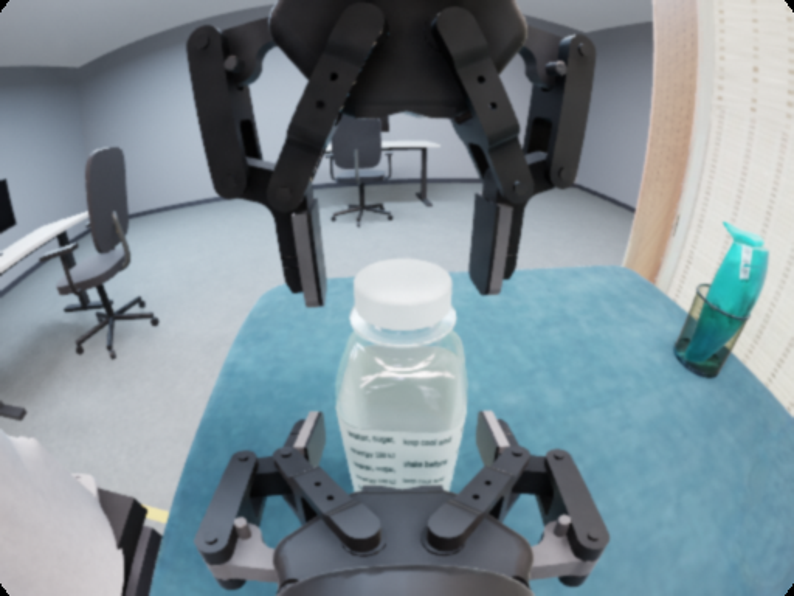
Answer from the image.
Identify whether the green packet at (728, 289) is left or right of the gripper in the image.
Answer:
Right.
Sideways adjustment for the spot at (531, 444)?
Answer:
11.5 cm to the right.
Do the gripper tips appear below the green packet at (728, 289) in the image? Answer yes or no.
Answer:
Yes.
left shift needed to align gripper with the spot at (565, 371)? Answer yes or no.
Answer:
No.
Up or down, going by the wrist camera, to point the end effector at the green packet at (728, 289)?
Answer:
Up.
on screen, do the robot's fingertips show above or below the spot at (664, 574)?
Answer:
Above.
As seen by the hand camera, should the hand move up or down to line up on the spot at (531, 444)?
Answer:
Down.
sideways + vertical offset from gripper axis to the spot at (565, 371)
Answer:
18.5 cm to the right; 4.1 cm down.
